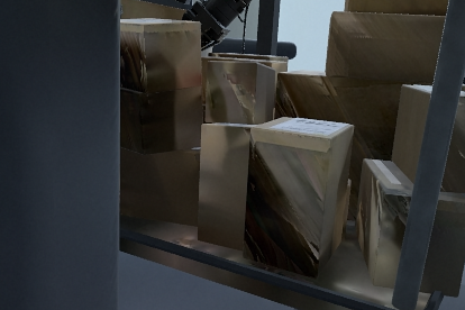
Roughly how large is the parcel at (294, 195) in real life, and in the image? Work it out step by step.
True size ≈ 20.8 cm
Edge pixels: (286, 270), (303, 118)
Size in the image = √((303 − 286)² + (270 − 118)²) = 153 px
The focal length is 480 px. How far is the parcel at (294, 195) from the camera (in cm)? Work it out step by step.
Distance = focal length × true size ÷ size in the image = 480 × 20.8 ÷ 153 = 65.3 cm
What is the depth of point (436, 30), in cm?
72.2
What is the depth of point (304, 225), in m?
0.595
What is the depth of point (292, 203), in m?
0.598
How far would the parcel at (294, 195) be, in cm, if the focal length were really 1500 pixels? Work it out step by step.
Distance = focal length × true size ÷ size in the image = 1500 × 20.8 ÷ 153 = 203.9 cm
